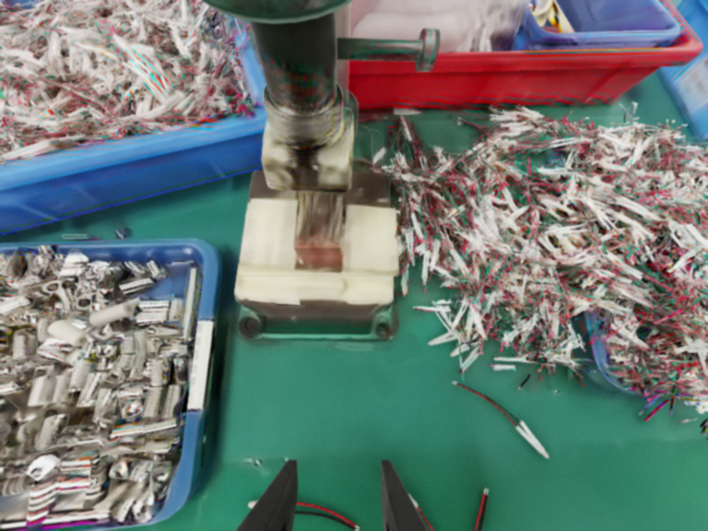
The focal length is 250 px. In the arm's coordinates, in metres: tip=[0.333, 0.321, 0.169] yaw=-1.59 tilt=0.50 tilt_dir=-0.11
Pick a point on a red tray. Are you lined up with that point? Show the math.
Red tray: pixel (555, 75)
Where the gripper would land: (339, 415)
Offset right in the picture ≈ 0.196 m
Offset up in the picture ≈ 0.286 m
Picture right, in the arm's axes = (cos(yaw), sin(yaw)) = (cos(-1.59), sin(-1.59)) = (-0.019, -1.000)
Picture up, in the arm's axes = (-sin(yaw), cos(yaw)) = (1.000, -0.019)
Move = offset right · picture right + offset up · picture up = 0.196 · (-0.019, -1.000) + 0.286 · (1.000, -0.019) = (0.282, -0.201) m
Target = tip + move = (0.333, 0.321) + (0.282, -0.201) = (0.615, 0.120) m
Length of the move = √(0.282² + (-0.201)²) = 0.346 m
Lined up (within 0.02 m)? 0.346 ≥ 0.02, so no
